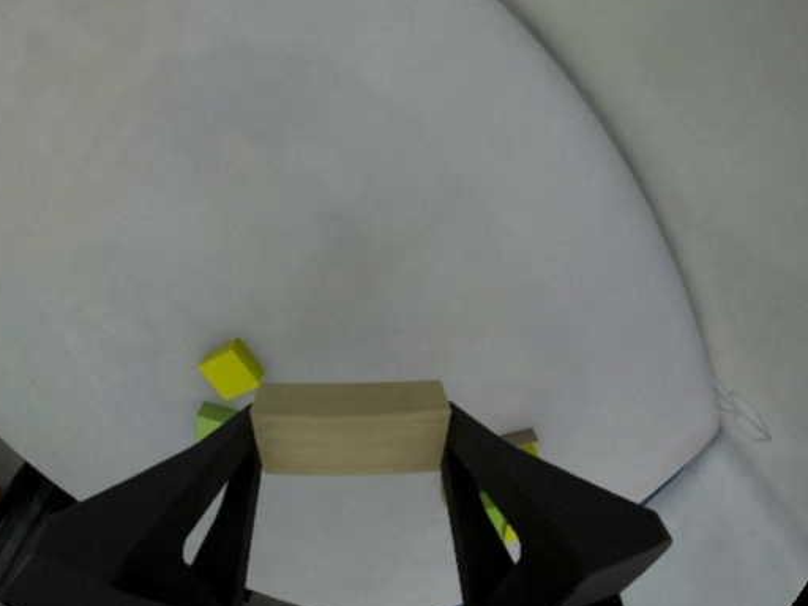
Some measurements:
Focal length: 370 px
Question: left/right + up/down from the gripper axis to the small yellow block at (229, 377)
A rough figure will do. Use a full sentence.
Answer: The alignment correction needed for the small yellow block at (229, 377) in the end effector's frame is 7 centimeters left and 5 centimeters down.

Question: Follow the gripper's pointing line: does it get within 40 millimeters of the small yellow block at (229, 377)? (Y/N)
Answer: N

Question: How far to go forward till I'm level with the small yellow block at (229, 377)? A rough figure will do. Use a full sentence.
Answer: For the fingertips to be even with the small yellow block at (229, 377), the arm must advance 8 centimeters.

